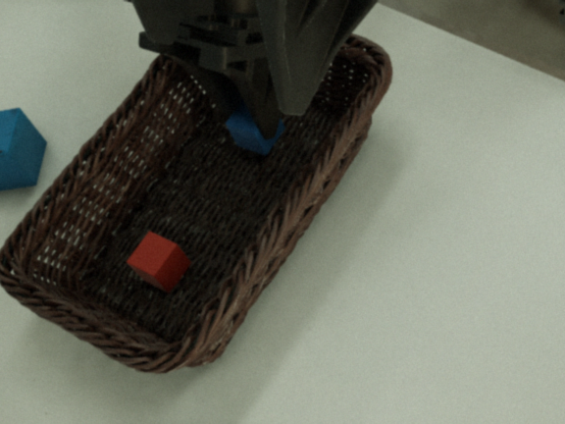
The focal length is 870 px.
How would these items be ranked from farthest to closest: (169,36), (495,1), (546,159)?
1. (495,1)
2. (546,159)
3. (169,36)

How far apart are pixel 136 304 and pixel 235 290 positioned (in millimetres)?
124

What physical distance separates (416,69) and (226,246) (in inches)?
8.72

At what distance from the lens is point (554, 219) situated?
0.61m

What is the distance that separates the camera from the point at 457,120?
67.8 cm

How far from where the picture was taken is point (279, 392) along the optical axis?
592mm

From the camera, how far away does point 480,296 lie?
589 millimetres

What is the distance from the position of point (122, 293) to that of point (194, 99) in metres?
0.18

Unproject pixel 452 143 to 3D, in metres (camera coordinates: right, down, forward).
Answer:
(0.131, -0.052, 0.667)

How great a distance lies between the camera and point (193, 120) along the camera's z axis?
740 millimetres

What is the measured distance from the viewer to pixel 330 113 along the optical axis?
703mm

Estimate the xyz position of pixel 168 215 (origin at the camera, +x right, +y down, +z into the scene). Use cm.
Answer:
(-9.0, 0.3, 68.7)

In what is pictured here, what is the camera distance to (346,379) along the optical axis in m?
0.58

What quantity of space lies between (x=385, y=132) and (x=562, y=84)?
5.56 inches

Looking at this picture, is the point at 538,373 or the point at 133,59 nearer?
the point at 538,373

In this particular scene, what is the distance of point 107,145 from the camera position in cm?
67.8

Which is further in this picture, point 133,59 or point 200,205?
point 133,59

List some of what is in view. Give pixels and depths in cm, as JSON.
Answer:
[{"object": "dark brown woven basket", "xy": [112, 336], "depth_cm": 58.0}, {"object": "small red block", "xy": [153, 268], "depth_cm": 62.4}]
